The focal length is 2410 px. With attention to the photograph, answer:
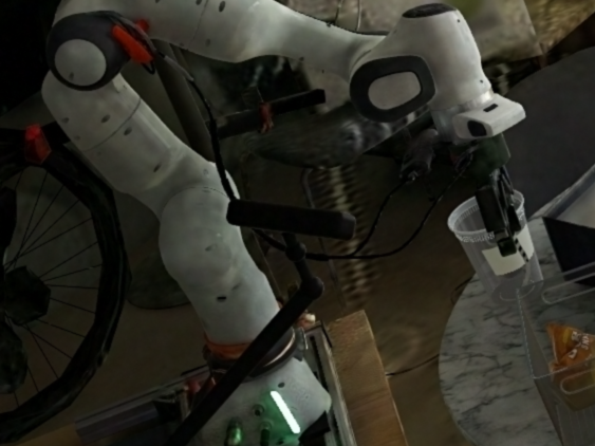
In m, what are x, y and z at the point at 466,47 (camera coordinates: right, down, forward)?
(0.222, -0.231, 3.165)

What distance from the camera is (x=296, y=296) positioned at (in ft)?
8.86

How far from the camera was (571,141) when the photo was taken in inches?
162.42

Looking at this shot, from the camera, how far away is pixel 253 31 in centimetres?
316.0

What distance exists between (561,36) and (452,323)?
5.378 ft

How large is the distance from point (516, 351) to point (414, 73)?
1.637 feet

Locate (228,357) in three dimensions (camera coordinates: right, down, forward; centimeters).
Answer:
(-9.7, 19.0, 339.9)

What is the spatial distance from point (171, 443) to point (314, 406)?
682 millimetres

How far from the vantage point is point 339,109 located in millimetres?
5228

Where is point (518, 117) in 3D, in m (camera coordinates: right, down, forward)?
(0.289, -0.138, 3.161)

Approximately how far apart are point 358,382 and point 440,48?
64.6 centimetres

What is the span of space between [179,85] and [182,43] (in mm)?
434

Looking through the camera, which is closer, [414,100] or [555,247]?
[414,100]

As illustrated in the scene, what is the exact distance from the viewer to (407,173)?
317.4 centimetres

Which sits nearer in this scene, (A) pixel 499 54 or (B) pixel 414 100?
(B) pixel 414 100

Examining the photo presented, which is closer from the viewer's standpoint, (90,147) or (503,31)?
(90,147)

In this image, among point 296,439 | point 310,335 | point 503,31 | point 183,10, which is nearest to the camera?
point 183,10

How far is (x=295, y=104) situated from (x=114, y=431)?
598 millimetres

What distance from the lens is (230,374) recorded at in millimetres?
2746

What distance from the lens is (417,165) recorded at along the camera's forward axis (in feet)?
10.40

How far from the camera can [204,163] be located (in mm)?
3362

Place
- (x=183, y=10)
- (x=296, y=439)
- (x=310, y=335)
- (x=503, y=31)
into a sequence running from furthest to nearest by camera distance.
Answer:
(x=503, y=31) > (x=310, y=335) > (x=296, y=439) > (x=183, y=10)

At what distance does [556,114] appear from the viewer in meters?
4.11
